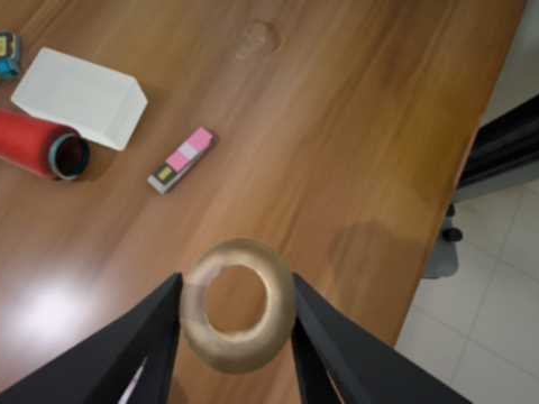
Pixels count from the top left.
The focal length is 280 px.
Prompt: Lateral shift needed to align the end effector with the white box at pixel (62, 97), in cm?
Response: left by 15.8

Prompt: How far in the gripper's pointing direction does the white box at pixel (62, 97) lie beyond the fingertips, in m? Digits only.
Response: 0.178

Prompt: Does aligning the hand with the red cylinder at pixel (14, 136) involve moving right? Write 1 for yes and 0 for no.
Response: 0

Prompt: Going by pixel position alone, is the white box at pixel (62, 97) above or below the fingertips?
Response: above

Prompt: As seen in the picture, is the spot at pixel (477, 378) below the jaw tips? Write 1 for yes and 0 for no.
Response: 1

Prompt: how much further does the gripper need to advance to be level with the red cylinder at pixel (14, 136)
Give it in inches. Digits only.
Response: 5.6

